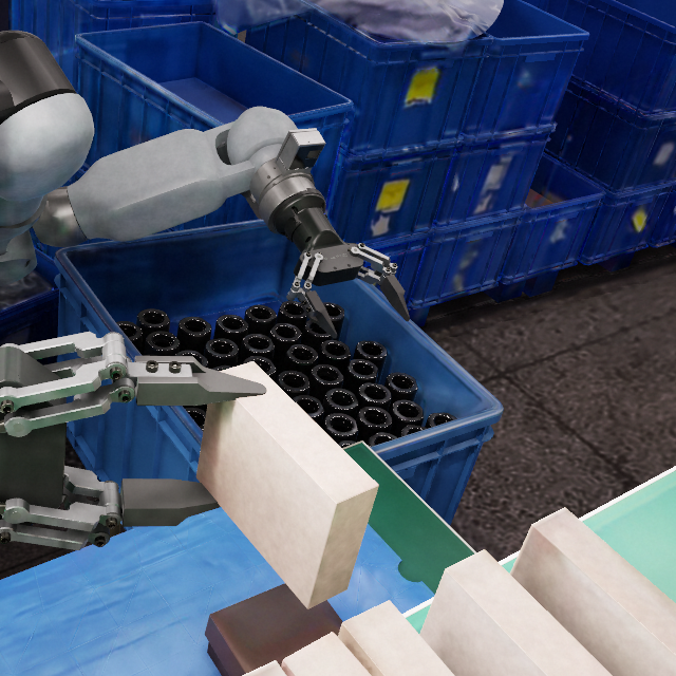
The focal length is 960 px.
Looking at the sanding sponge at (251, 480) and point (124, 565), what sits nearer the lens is the sanding sponge at (251, 480).
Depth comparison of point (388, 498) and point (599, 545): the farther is point (388, 498).
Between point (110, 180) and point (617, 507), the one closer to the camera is point (617, 507).
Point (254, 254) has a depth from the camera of 1.604 m.
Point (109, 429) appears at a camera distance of 1.365 m.
